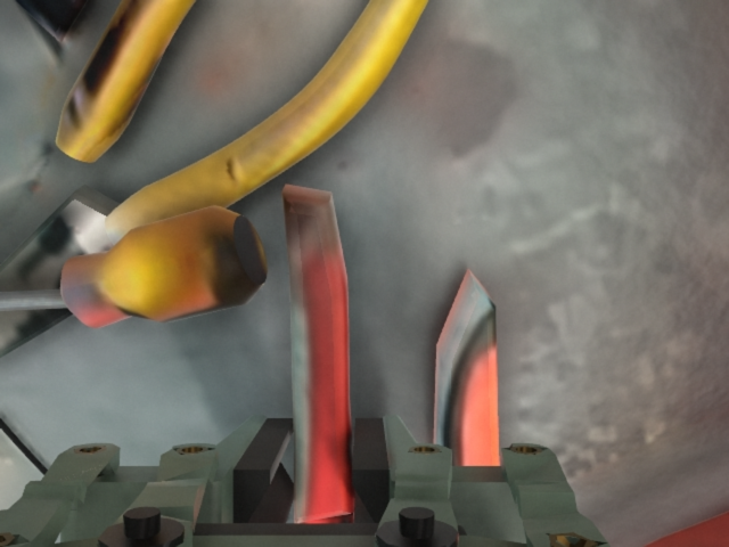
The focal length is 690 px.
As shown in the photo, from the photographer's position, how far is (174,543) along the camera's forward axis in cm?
8.6

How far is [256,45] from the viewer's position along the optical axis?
17.0 cm

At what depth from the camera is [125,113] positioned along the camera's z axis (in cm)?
16.5

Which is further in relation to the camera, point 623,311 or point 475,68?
point 623,311

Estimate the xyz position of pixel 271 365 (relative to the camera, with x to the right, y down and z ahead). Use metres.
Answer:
(-0.026, 0.026, 0.197)

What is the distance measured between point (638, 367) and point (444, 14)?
11.2 centimetres

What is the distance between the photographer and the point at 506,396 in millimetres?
201

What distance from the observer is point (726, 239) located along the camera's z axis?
0.613 feet

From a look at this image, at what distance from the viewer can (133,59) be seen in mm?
158

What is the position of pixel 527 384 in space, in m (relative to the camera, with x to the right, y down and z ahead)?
(0.047, 0.032, 0.200)

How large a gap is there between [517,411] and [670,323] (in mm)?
49

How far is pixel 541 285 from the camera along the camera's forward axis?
190 millimetres

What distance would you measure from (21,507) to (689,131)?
169 mm

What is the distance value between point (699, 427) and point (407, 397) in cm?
8.7

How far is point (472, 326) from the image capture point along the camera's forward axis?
0.594 feet

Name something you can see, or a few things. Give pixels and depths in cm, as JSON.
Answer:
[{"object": "thin black strand", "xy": [41, 468], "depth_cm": 20.5}, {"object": "screwdriver", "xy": [232, 256], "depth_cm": 15.2}]

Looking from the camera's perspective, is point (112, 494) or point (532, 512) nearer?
point (532, 512)

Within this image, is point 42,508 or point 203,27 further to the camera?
point 203,27
